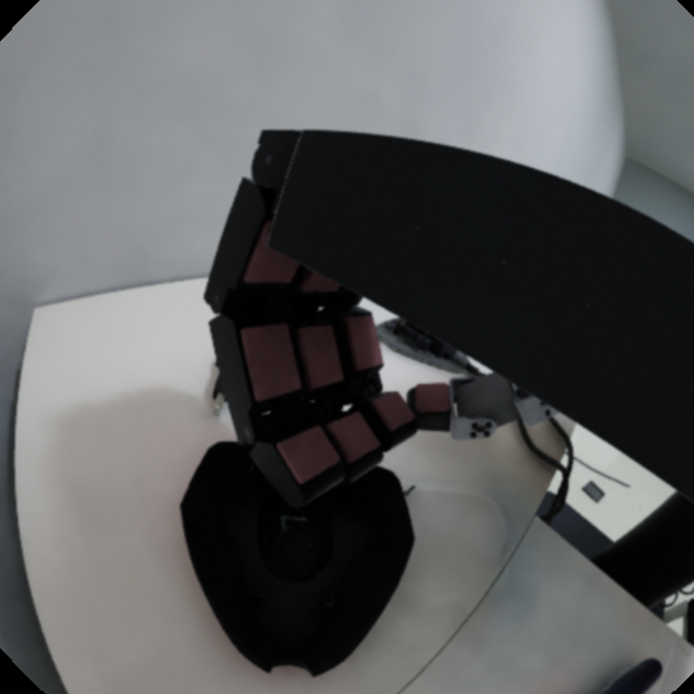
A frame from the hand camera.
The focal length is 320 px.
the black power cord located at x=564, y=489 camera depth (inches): 11.0
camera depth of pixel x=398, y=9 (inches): 13.4
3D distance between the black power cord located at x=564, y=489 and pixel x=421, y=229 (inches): 14.4
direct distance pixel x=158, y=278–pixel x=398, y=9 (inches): 24.3
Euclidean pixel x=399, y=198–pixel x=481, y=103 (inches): 34.4
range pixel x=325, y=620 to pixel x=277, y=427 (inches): 4.5
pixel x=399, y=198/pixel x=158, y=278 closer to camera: pixel x=399, y=198
